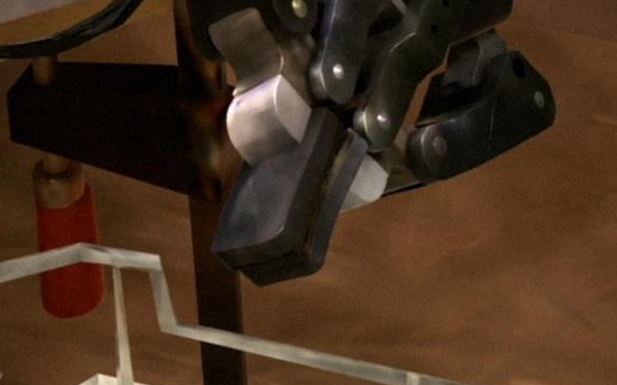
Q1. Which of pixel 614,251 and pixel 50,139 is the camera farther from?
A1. Checking pixel 614,251 against pixel 50,139, the farther from the camera turns out to be pixel 614,251.

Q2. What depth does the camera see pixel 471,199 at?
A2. The depth of pixel 471,199 is 6.7ft.

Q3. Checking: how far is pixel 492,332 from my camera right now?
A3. Pixel 492,332 is at a depth of 6.3ft.

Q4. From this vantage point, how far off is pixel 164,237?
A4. The depth of pixel 164,237 is 6.6ft.

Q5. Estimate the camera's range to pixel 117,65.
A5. The depth of pixel 117,65 is 3.0ft.

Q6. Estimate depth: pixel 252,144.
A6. Pixel 252,144 sits 1.8ft from the camera.

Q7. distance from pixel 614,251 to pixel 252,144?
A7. In the real scene, pixel 614,251 and pixel 252,144 are separated by 4.8ft, point to point.

